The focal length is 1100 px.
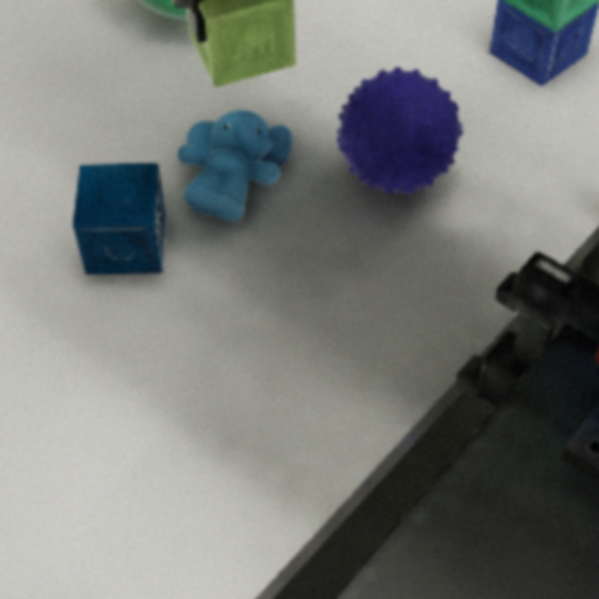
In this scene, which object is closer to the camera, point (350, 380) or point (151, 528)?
point (151, 528)

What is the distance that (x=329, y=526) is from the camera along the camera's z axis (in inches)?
25.76

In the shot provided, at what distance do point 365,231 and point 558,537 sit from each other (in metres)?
0.305

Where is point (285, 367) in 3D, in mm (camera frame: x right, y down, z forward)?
(-9, 44, 707)

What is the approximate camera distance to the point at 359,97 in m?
0.749

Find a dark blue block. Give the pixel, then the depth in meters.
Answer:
(126, 206), 0.722 meters

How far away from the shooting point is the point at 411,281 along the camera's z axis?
29.43 inches

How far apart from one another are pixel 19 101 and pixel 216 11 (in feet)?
0.897

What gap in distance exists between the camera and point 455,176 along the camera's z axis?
804mm

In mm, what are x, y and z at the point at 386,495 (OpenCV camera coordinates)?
(115, 262, 1466)

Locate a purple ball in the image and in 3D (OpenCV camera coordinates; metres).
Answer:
[419,130], at (0.079, -0.110, 0.732)

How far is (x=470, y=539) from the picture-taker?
52.6cm

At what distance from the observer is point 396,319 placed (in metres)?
0.729

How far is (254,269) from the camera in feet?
2.477

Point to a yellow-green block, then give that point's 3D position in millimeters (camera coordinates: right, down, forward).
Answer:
(256, 40), at (-26, -154, 663)

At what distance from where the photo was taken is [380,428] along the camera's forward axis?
2.231 ft

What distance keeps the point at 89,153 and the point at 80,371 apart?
19.4cm

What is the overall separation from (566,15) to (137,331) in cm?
38.6

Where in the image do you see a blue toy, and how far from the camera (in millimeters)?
(225,172), 776 millimeters
